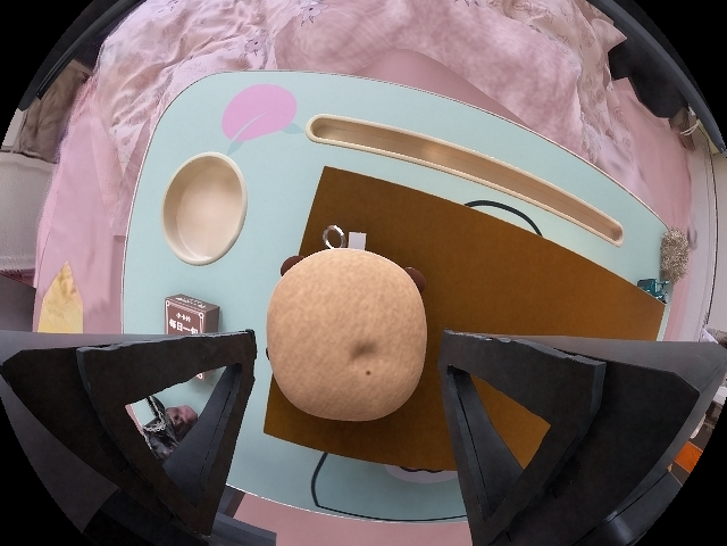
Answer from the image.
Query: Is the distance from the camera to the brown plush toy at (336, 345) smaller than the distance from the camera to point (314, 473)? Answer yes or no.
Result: yes
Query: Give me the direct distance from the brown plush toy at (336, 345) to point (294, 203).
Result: Best guess: 12.7 centimeters.
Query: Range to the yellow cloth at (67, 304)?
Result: 36.1 centimeters or so.
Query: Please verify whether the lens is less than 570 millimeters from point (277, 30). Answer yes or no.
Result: yes
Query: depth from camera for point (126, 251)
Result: Looks like 17.2 centimeters.
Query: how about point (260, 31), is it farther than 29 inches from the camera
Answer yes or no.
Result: no
